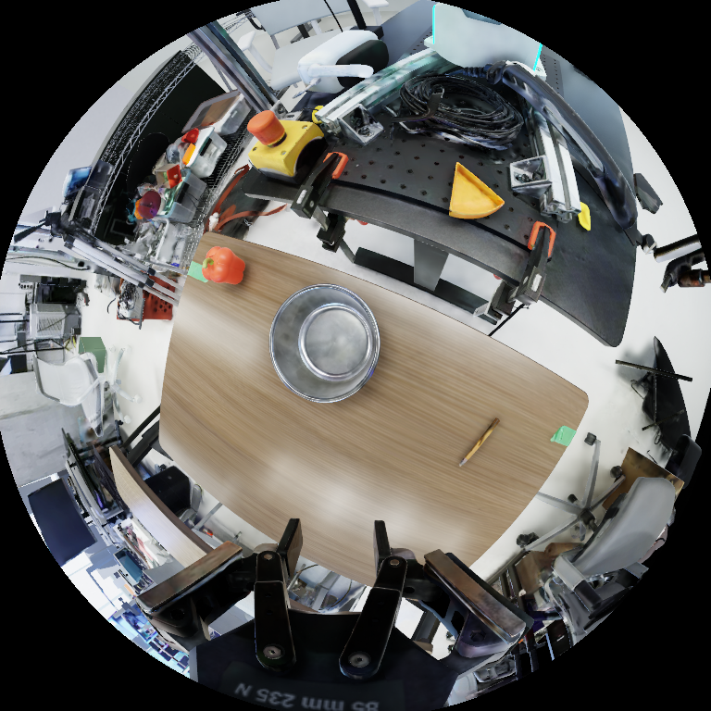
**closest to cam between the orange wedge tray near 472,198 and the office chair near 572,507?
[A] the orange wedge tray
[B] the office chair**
[A] the orange wedge tray

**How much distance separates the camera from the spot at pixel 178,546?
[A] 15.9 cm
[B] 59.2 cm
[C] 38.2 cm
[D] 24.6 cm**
[D] 24.6 cm

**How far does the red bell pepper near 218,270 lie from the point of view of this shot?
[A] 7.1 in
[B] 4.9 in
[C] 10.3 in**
[C] 10.3 in

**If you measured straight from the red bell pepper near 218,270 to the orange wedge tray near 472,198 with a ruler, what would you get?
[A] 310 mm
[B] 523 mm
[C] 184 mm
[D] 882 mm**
[A] 310 mm

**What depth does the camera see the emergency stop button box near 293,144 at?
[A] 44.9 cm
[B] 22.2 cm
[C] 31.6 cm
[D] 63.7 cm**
[B] 22.2 cm

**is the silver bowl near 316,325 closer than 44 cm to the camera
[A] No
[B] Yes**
[B] Yes

